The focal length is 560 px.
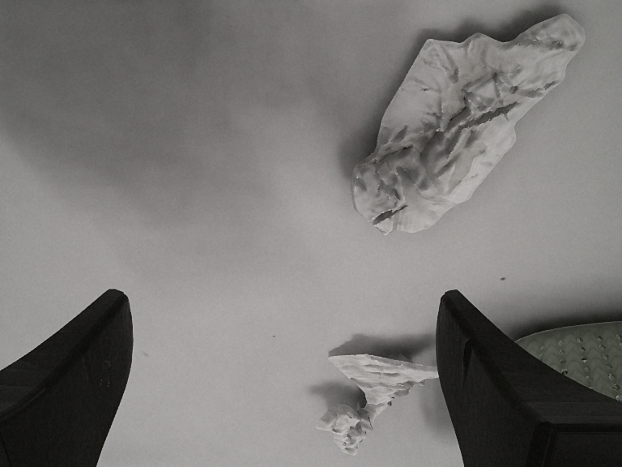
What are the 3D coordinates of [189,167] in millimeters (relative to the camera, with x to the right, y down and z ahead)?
(-48, -26, 221)

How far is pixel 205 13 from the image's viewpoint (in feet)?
0.579

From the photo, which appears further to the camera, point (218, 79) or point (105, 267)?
point (105, 267)

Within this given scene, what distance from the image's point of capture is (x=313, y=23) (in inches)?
7.03

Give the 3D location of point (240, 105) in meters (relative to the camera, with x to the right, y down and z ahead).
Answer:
(-0.025, -0.045, 0.201)

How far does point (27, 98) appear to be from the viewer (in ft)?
0.652

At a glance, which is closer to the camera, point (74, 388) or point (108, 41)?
point (74, 388)

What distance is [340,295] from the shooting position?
0.915 feet

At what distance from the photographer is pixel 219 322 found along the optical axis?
0.296 metres

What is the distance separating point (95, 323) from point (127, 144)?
91 millimetres

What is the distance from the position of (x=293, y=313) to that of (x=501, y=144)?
5.41 inches

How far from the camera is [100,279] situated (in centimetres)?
27.0

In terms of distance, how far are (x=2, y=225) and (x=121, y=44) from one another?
0.364 feet

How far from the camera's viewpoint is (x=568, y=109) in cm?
20.1

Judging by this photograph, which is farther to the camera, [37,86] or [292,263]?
[292,263]

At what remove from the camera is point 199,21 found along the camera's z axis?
0.178 meters

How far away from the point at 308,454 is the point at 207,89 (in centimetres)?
30.8
